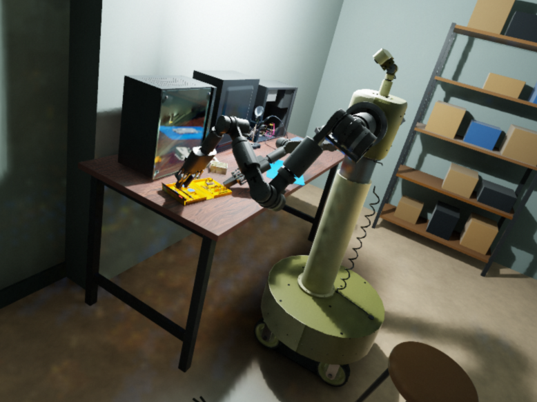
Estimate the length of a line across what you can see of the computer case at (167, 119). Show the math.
Real size: about 44.8 cm
Endpoints: (163, 176), (171, 75)
Size in the image = sqrt((171 - 163)^2 + (176 - 75)^2) = 101 px
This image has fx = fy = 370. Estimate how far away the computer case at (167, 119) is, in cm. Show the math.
Distance from the camera = focal length * real size / size in the image = 370 * 44.8 / 101 = 164.1 cm
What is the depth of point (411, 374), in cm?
129.2
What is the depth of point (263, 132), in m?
2.618
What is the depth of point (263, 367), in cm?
171.3
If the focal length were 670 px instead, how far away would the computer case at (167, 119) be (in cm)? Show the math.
Distance from the camera = focal length * real size / size in the image = 670 * 44.8 / 101 = 297.2 cm
